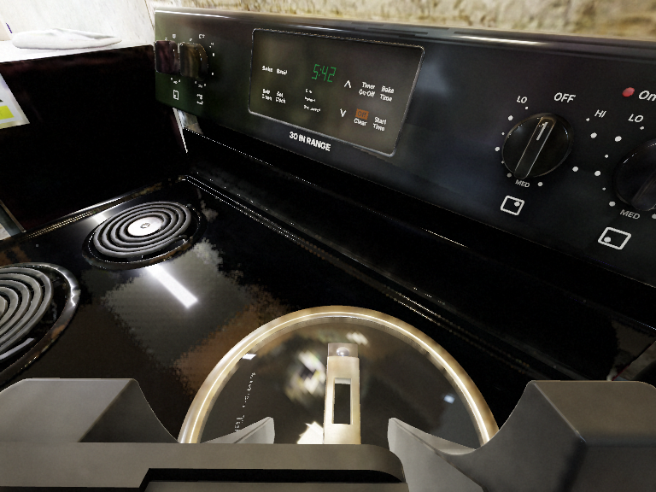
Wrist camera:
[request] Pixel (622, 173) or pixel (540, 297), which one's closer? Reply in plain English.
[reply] Closer: pixel (622, 173)
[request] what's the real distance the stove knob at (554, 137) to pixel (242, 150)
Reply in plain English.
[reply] Straight line: 45.6 centimeters.
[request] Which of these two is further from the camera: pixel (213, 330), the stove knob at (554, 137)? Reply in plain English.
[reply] The farther one is pixel (213, 330).
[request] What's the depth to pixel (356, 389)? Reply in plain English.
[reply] Its depth is about 15.5 centimeters.
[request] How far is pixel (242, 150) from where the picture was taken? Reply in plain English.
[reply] The camera is 54.8 centimeters from pixel (242, 150).
